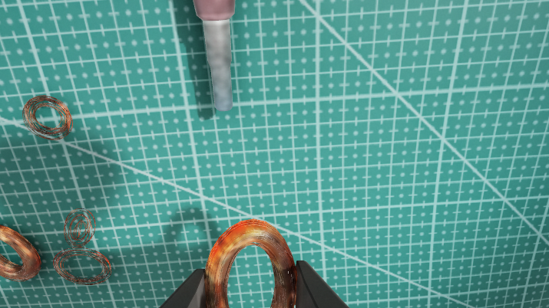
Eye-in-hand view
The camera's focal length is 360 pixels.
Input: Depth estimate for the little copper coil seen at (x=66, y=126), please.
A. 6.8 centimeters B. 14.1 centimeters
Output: B
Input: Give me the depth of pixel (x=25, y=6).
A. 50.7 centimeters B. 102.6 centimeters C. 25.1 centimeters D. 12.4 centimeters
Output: D
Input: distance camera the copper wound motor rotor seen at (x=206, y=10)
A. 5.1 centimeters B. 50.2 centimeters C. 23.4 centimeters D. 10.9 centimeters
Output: D
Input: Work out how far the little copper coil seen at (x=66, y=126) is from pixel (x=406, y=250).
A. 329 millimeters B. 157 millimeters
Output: B
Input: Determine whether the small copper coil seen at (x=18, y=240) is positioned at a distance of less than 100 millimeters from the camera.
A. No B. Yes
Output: A
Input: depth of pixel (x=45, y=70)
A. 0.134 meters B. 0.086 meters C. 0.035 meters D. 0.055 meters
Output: A
